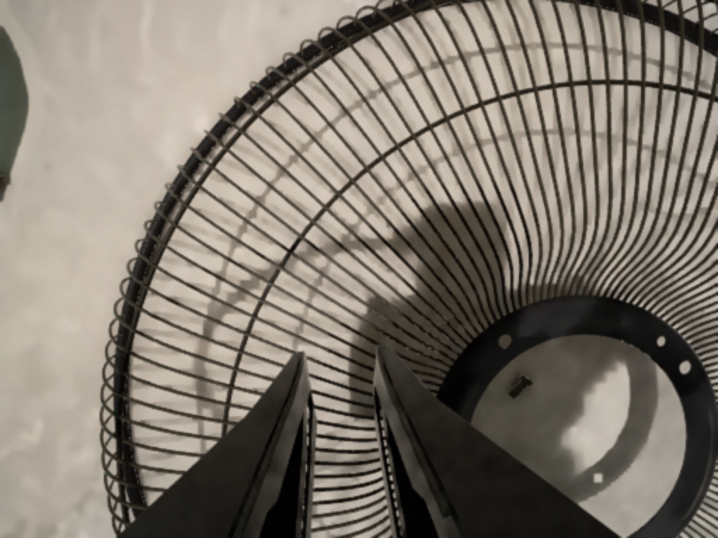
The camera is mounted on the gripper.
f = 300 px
For this image, determine the depth of the black fan cage at [462, 377]. Answer in a sentence.
That's 150 mm.
Depth of the point at [149, 243] from the viewer? Tell me briefly.
185 mm or so.
which one closer to camera, the point at [272, 73] or the point at [481, 377]? Tell me briefly.
The point at [481, 377], it seems.
which one closer to camera, the point at [431, 481] or the point at [617, 317]? Answer in a sentence.
That would be the point at [431, 481].
Give me the depth of the point at [505, 245]. Tell me briefly.
Estimated at 132 mm.
How far back from the lens is the point at [478, 390]? Tell me briefly.
151 mm, roughly.
Calculate the distance from the black fan cage at [462, 377] to the point at [272, 73]. Tell me briefly.
Around 201 mm.
